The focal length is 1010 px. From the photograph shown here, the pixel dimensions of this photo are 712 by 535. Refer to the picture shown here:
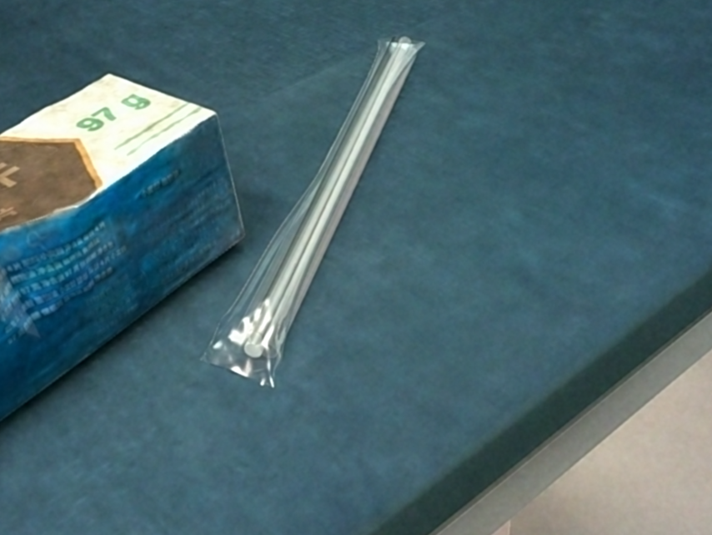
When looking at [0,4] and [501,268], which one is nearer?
[501,268]

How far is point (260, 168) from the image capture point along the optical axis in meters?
0.38

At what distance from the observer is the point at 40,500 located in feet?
0.85

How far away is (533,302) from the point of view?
1.026 feet

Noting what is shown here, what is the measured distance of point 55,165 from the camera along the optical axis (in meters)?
0.29

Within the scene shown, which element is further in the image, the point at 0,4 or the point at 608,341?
the point at 0,4

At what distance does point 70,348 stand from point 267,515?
0.263 feet

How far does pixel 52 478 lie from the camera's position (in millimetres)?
263

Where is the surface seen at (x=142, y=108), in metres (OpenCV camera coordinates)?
(-0.067, -0.050, 0.316)

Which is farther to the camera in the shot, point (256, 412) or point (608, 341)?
point (608, 341)

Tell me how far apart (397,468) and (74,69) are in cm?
26.9

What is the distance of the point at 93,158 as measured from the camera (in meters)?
0.29

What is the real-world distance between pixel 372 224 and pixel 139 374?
0.10 m

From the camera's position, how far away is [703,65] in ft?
1.41

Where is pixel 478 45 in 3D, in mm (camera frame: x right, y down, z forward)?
(55, -99, 452)

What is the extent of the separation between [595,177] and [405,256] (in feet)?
0.27

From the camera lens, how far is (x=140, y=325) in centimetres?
31.0
